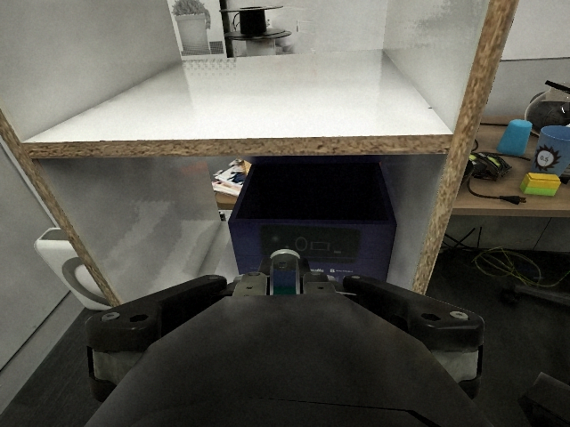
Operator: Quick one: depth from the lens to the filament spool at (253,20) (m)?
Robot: About 0.932m.
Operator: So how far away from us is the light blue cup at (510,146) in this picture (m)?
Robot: About 0.920m.
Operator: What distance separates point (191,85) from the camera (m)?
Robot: About 0.320m.
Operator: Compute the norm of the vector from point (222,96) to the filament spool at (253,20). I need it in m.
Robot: About 0.815m.
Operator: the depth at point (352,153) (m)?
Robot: About 0.190m.
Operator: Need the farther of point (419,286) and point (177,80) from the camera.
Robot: Point (177,80).
